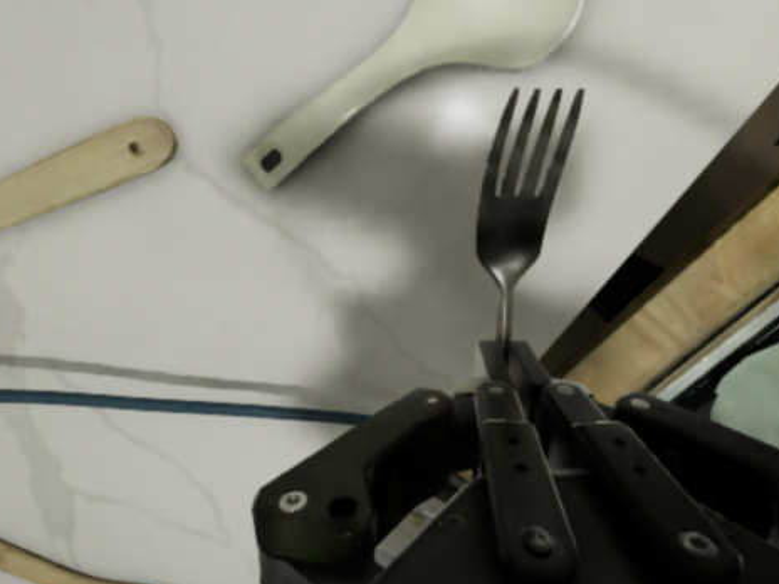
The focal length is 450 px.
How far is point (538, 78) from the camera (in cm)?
23.3
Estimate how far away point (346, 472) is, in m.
0.092
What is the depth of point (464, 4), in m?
0.219
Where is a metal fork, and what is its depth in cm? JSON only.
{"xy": [501, 240], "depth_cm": 15.6}
